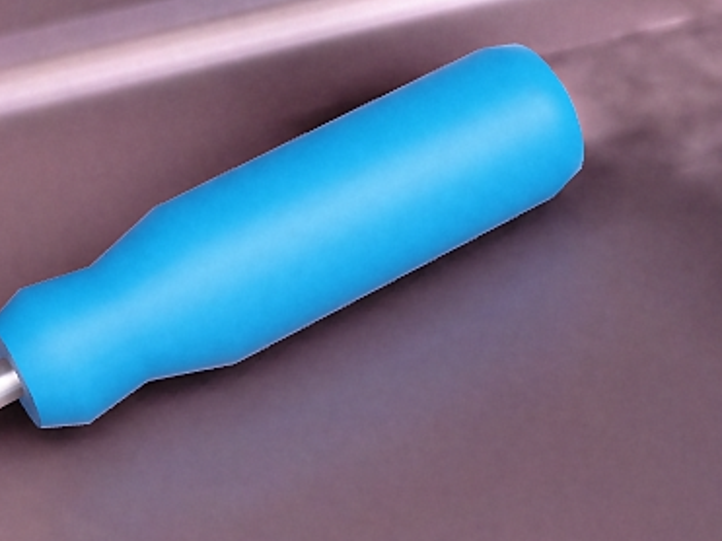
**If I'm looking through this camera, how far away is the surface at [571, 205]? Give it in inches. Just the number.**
12.1

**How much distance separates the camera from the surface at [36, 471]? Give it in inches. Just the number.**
11.1

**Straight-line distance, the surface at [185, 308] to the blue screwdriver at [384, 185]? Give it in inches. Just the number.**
1.3

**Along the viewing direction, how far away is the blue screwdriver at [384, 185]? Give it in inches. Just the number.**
11.1

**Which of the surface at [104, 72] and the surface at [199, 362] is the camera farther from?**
surface at [104, 72]

